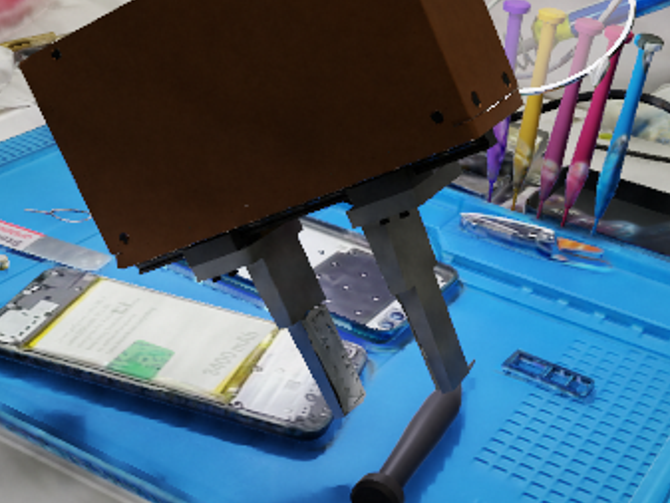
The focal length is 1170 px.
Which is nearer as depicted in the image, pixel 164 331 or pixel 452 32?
pixel 452 32

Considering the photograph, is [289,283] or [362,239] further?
[362,239]

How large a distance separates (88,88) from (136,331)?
12.3 centimetres

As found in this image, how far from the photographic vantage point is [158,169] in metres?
0.409

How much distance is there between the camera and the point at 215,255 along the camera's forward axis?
0.414m

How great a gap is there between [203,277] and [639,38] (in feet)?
0.885

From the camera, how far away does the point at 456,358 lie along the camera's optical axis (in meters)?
0.407

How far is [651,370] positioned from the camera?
1.729 feet

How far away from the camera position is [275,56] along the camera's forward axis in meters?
0.371

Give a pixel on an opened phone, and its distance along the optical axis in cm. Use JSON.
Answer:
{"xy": [237, 356], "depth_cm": 48.5}

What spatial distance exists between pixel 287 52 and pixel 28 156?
1.057ft

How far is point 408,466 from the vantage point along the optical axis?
0.426 m

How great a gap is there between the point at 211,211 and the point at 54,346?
0.115 m

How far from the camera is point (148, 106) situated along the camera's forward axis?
40.2 centimetres

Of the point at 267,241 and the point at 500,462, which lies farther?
the point at 500,462

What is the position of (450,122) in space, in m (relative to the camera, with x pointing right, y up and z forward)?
(0.034, 0.039, 0.351)

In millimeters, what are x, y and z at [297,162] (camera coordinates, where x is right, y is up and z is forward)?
(-12, 29, 381)

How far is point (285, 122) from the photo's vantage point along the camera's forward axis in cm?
37.8
